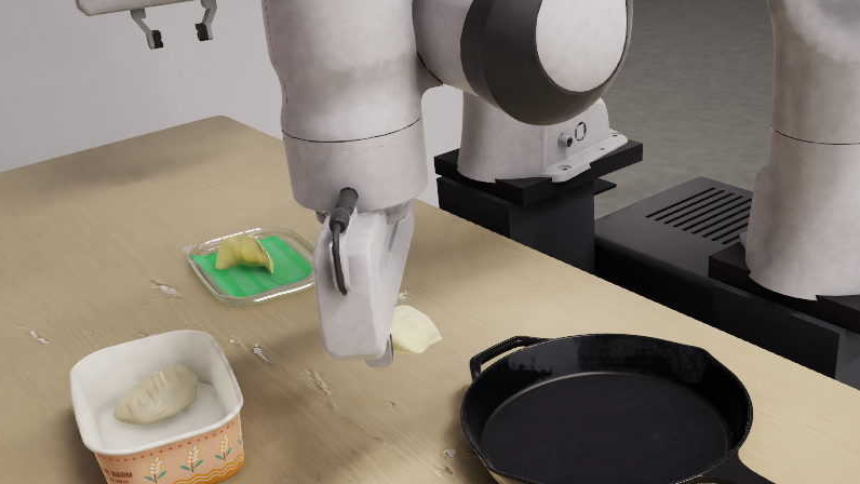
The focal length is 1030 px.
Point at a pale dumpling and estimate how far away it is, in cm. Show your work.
Pixel: (405, 332)
Edges: (412, 354), (418, 311)
Size in pixels = sqrt((418 - 412)^2 + (354 - 311)^2) = 43 px
Actual size: about 3.1 cm
Depth = focal length * actual size / size in pixels = 1030 * 3.1 / 43 = 74.3 cm
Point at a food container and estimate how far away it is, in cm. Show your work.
Pixel: (159, 469)
Edges: (82, 440), (240, 390)
Size in pixels = sqrt((240 - 82)^2 + (440 - 390)^2) = 166 px
Actual size: about 11.6 cm
Depth = focal length * actual size / size in pixels = 1030 * 11.6 / 166 = 72.0 cm
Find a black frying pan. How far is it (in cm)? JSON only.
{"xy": [630, 433], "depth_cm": 78.1}
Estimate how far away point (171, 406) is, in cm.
83.0
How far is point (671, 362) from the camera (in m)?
0.834
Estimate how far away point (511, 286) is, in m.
1.020
